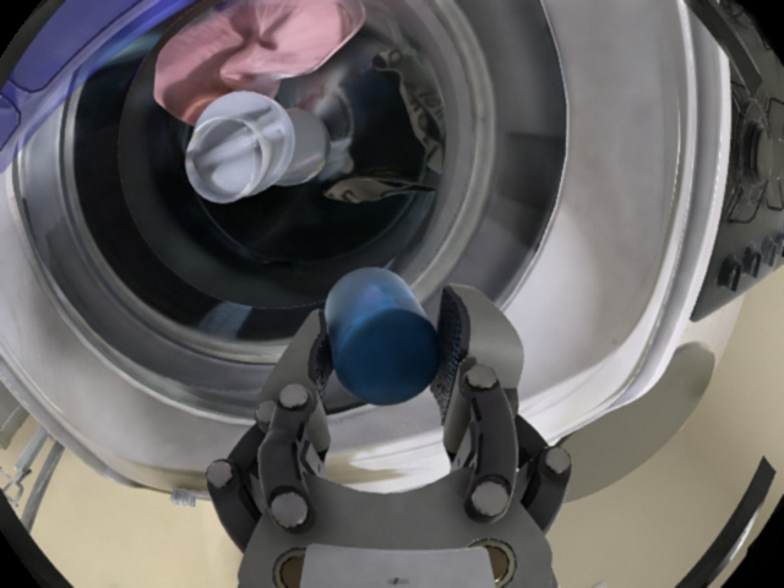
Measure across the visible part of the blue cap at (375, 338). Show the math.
Physical size ~ 3.7 cm
Edges: (334, 365), (422, 309)
Size in the image = sqrt((422 - 334)**2 + (365 - 309)**2) = 104 px
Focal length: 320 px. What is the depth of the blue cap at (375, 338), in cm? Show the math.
Distance = focal length * physical size / size in the image = 320 * 3.7 / 104 = 11.4 cm
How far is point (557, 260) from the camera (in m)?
0.17
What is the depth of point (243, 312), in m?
0.31
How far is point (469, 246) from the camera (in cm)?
22.4
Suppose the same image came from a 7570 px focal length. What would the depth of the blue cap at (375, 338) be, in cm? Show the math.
Distance = focal length * physical size / size in the image = 7570 * 3.7 / 104 = 269.3 cm
